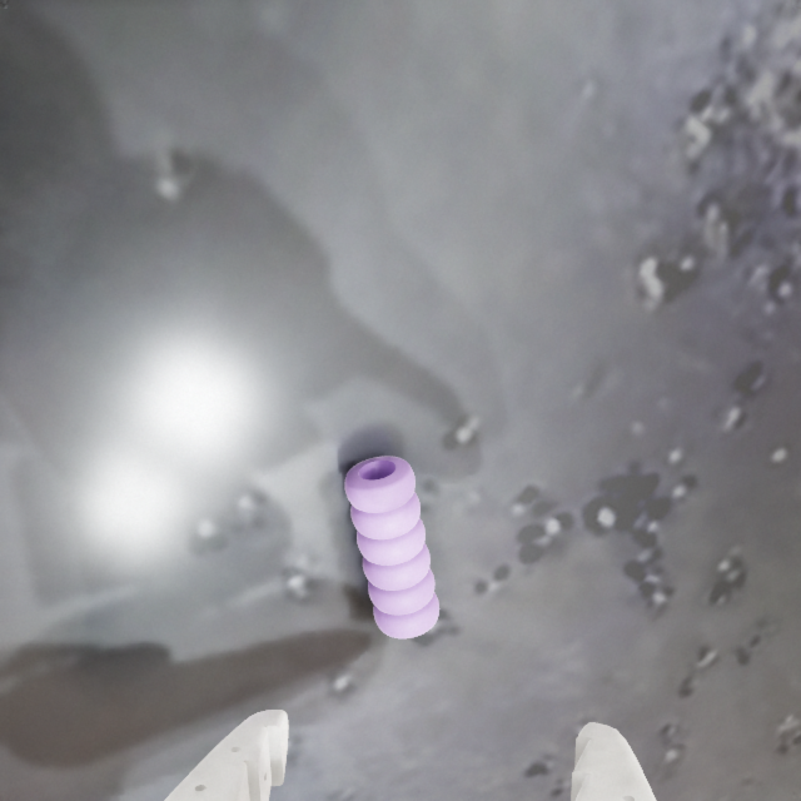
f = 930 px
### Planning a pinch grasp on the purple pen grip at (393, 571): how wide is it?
about 1.3 cm

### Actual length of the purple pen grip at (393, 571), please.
about 3.9 cm

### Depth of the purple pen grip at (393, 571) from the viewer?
about 18.6 cm

